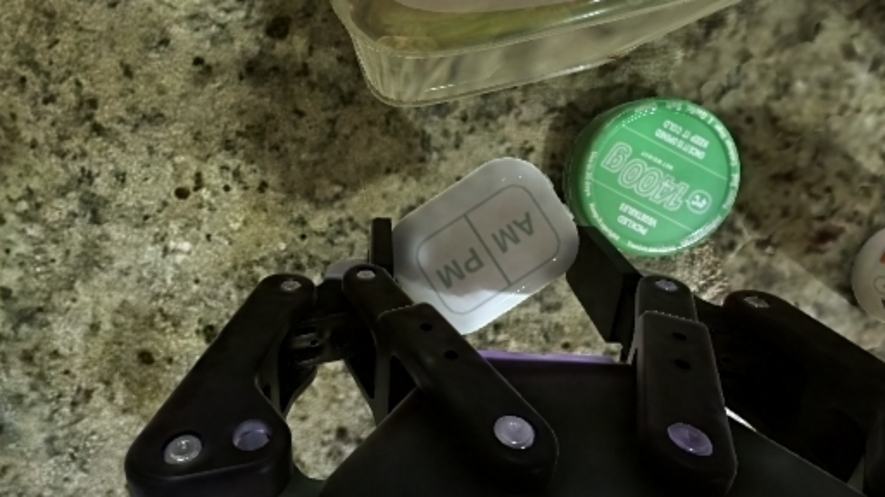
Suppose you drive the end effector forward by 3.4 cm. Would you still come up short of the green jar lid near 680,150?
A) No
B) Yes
B)
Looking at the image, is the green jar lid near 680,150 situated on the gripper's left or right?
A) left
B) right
B)
